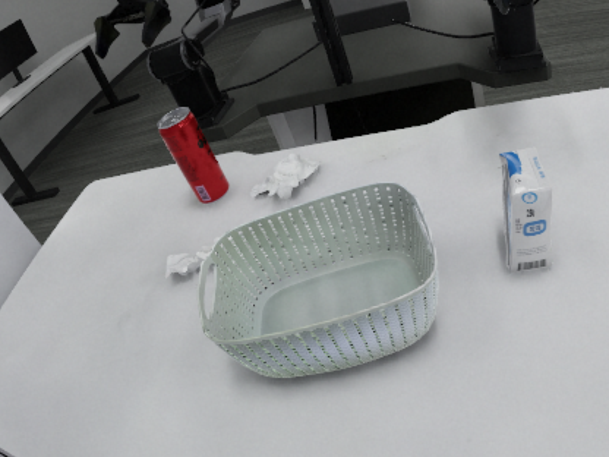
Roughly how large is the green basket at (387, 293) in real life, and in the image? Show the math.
True size ≈ 21.7 cm
Edges: (200, 322), (436, 251)
Size in the image = √((436 − 200)² + (322 − 251)²) = 246 px
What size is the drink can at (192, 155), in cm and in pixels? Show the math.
True size ≈ 15.5 cm
Edges: (169, 111), (217, 201)
Size in the image = √((217 − 169)² + (201 − 111)²) = 102 px
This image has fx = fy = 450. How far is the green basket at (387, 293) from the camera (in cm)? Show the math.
Depth = focal length × true size ÷ size in the image = 450 × 21.7 ÷ 246 = 39.7 cm
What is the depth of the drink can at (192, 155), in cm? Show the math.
Depth = focal length × true size ÷ size in the image = 450 × 15.5 ÷ 102 = 68.4 cm
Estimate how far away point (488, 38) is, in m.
0.828
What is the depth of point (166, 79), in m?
0.809
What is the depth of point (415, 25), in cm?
100.2
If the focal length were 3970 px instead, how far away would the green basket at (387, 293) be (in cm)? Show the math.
Depth = focal length × true size ÷ size in the image = 3970 × 21.7 ÷ 246 = 350.2 cm
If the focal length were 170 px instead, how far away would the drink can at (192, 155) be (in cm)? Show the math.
Depth = focal length × true size ÷ size in the image = 170 × 15.5 ÷ 102 = 25.8 cm
